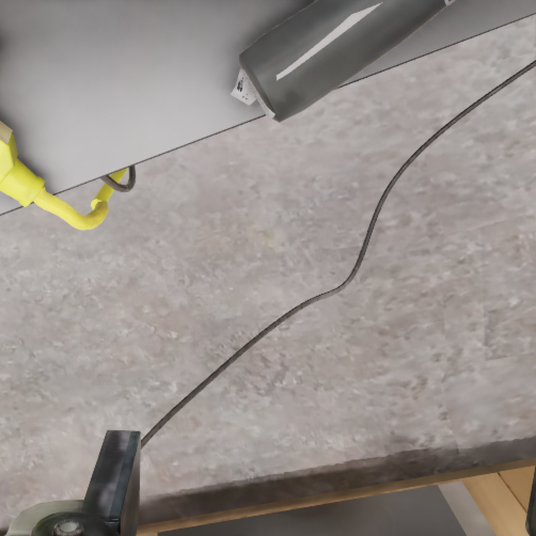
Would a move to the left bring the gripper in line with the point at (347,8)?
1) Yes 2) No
2
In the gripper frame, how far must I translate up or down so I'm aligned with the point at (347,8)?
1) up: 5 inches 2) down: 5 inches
1
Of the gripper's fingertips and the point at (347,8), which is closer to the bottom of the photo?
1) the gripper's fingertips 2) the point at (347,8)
1
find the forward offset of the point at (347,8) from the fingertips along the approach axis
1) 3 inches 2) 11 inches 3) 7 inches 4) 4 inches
2
